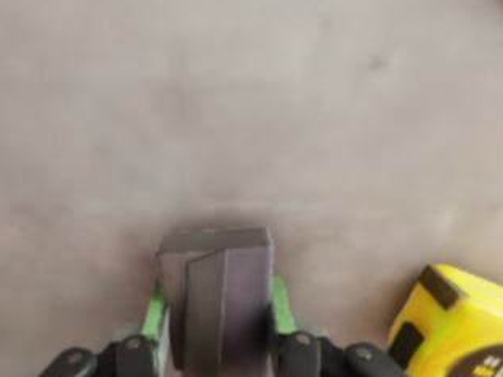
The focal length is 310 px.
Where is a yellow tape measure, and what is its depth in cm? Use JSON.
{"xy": [450, 352], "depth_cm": 14.3}
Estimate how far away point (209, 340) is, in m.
0.14
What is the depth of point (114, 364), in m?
0.11
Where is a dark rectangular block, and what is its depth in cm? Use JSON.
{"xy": [207, 334], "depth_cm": 13.6}
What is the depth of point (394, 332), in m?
0.17
